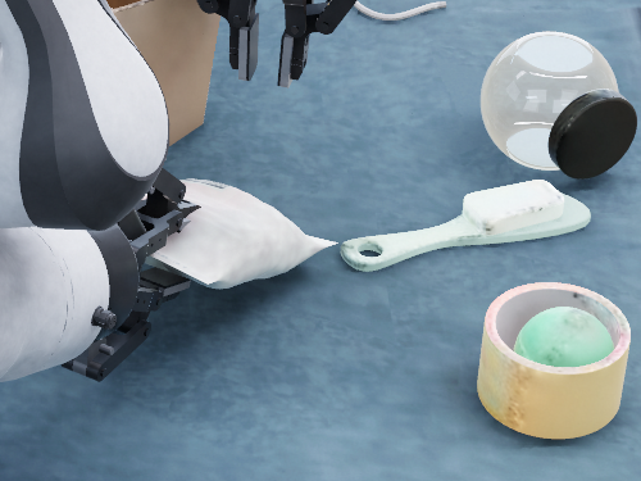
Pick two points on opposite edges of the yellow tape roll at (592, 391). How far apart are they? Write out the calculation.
Actual size ~ 8.6 cm
Opposite edges: (480, 350), (625, 371)
Apparent size = sqrt((625 - 480)**2 + (371 - 350)**2) = 147 px
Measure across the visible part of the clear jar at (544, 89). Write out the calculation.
Actual size ~ 9.3 cm
Opposite edges: (499, 148), (584, 39)
Apparent size = sqrt((584 - 499)**2 + (148 - 39)**2) = 138 px
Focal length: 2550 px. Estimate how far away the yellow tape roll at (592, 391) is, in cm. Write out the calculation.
Depth = focal length * actual size / apparent size = 2550 * 8.6 / 147 = 149.2 cm
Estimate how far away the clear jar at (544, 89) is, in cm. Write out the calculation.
Depth = focal length * actual size / apparent size = 2550 * 9.3 / 138 = 171.8 cm
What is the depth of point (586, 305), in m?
1.539
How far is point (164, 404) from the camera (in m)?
1.504
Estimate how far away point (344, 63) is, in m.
1.814
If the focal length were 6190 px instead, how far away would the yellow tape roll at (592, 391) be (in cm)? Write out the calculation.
Depth = focal length * actual size / apparent size = 6190 * 8.6 / 147 = 362.1 cm
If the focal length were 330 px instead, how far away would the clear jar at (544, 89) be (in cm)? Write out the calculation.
Depth = focal length * actual size / apparent size = 330 * 9.3 / 138 = 22.2 cm
